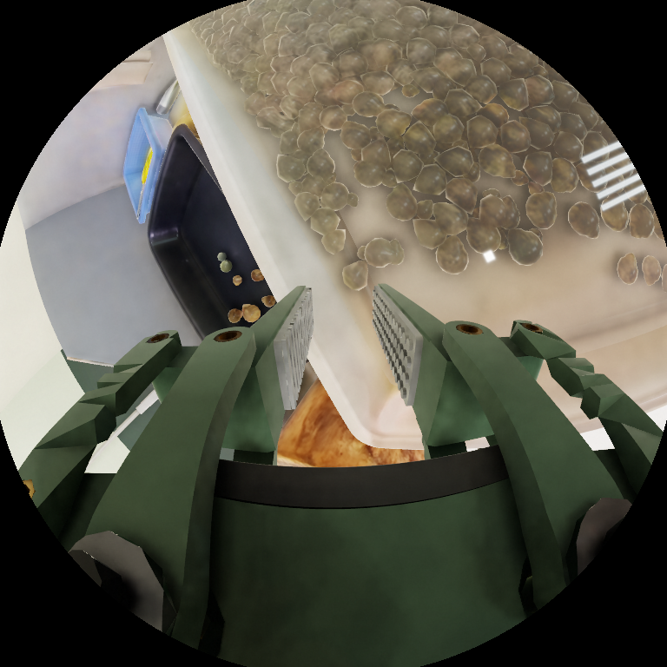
Pixel <198, 221> — depth? (Unit: centimetres) Tell me briefly. -> Maybe 30 cm.
Need depth of pixel <134, 164> from the camera. (Unit: centimetres) Tell me briefly. -> Estimated at 27 cm.
How far does the camera sit from pixel <291, 379>? (Unit: centimetres) Answer in a sentence. -> The camera is 6 cm from pixel <291, 379>.
How much distance separates the camera from pixel <167, 201>? (Unit: centimetres) Tell me briefly. -> 27 cm from the camera.
Checking: how far is pixel <95, 268> from my camera right now? (Unit: centimetres) Answer in a sentence. -> The depth is 26 cm.
